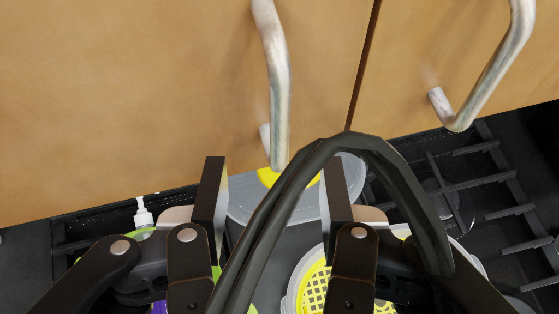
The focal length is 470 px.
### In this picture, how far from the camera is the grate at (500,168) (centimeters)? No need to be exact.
The camera is 78 centimeters from the grate at (500,168).

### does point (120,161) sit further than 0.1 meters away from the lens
yes

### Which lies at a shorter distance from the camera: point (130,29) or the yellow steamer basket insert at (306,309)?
Going with point (130,29).

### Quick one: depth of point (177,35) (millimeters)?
I'd say 194 millimeters.

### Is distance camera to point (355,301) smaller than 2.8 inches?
no

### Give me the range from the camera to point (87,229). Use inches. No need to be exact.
I'd estimate 30 inches.

